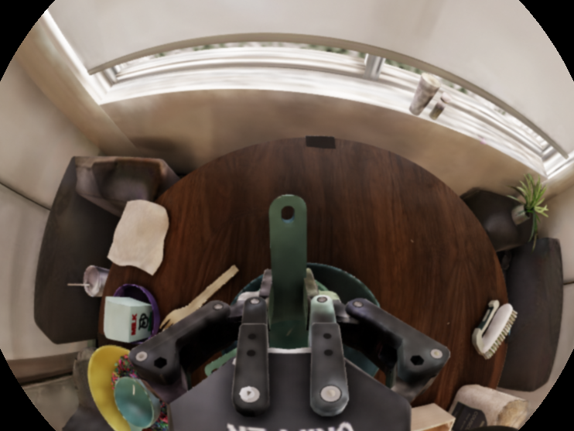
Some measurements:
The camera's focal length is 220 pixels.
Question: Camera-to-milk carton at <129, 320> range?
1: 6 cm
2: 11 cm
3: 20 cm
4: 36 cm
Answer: 3

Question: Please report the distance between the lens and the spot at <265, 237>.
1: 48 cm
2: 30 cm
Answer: 2

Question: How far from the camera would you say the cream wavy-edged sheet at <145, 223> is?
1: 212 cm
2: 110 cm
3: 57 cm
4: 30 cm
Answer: 4

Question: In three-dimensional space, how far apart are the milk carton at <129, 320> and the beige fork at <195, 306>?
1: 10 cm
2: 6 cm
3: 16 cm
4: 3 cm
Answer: 1

